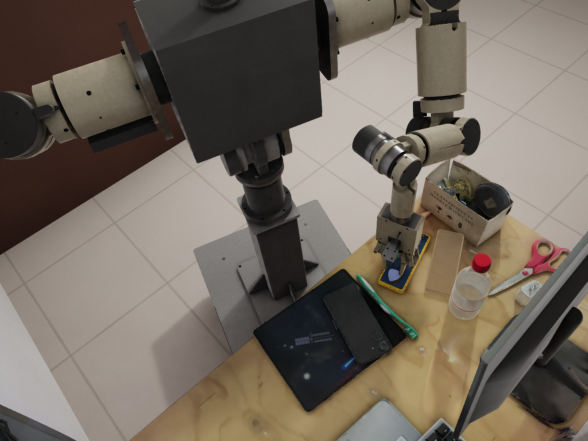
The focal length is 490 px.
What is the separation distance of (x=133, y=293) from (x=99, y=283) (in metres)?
0.170

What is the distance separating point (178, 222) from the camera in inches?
88.56

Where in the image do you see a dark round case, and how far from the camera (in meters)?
(499,196), 1.102 meters

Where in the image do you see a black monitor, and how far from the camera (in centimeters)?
[527, 359], 69.9 centimeters

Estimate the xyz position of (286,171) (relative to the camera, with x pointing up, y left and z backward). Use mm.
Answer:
(235, 36, -2372)

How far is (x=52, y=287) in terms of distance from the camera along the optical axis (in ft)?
6.890

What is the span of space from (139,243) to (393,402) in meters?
1.539

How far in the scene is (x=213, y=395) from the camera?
3.288 ft

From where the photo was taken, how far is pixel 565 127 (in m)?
2.369

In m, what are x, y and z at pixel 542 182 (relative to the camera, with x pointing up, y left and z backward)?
(0.170, -1.099, -2.186)

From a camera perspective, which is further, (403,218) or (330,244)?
(330,244)

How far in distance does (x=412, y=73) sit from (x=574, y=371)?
6.867 ft

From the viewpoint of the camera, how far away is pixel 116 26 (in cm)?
198.5

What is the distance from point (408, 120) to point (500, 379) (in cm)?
197.9

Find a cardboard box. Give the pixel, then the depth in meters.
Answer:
[453,218], 1.163 meters

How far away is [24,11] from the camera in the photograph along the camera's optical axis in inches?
68.22

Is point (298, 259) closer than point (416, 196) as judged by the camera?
Yes

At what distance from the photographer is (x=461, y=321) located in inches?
41.14

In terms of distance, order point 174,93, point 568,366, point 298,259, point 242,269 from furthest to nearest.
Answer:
1. point 242,269
2. point 298,259
3. point 568,366
4. point 174,93

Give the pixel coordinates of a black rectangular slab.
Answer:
(360,340)

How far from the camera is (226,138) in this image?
99.0 cm

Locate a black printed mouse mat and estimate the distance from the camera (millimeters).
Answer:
(287, 336), 1059 millimeters

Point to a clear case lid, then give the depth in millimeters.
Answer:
(444, 284), 1099 millimeters
